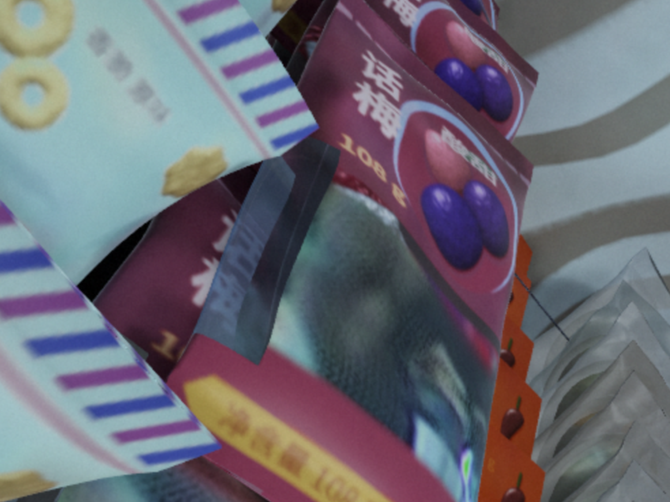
Depth-wise, the surface at (331, 223) or the surface at (6, 380): which comes first?
A) the surface at (6, 380)
B) the surface at (331, 223)
Answer: A)
Please report the distance between the lens and the surface at (364, 68).
A) 12.9 cm
B) 27.6 cm
C) 6.0 cm
Answer: B)
Determine the additional camera distance of the surface at (391, 79) over the surface at (48, 99).
A) 10.8 cm
B) 30.4 cm
C) 18.1 cm
D) 6.4 cm
Answer: A)
